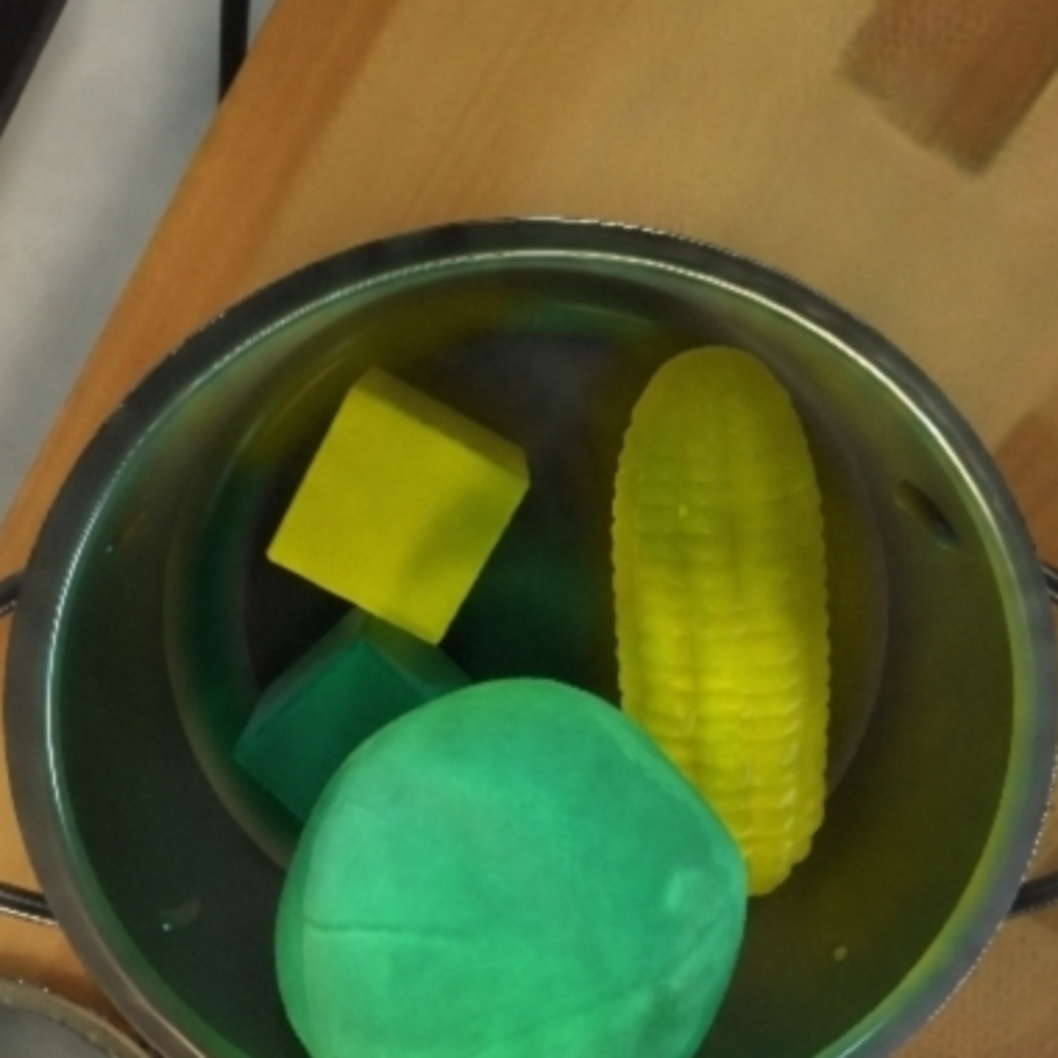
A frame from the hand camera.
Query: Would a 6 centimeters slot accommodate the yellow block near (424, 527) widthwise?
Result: yes
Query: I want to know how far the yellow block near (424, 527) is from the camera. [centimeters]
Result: 16.5 centimeters
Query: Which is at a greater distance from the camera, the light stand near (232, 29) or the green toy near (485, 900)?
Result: the light stand
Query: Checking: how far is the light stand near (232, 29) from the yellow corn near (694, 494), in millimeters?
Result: 566 millimeters
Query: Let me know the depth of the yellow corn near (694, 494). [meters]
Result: 0.161 meters
